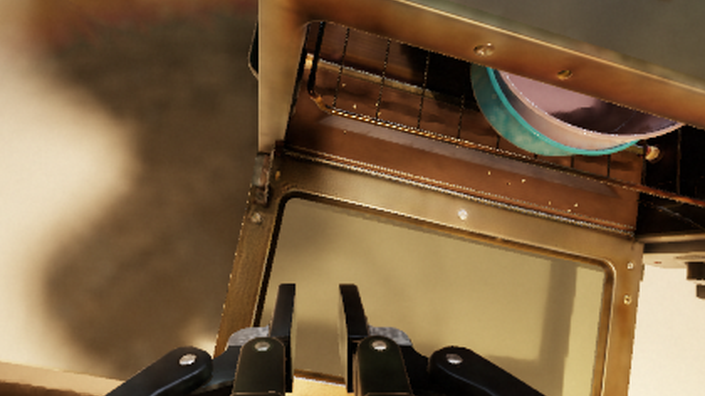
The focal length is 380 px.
* **gripper approach distance the oven wire rack at column 341, row 113:** 0.10 m
* **in-plane offset from the tool axis to the oven wire rack at column 341, row 113:** Right 0.01 m, up 0.07 m
* **the blue bowl at column 497, row 118 or the spot at column 2, row 234 nearest fingertips:** The blue bowl at column 497, row 118
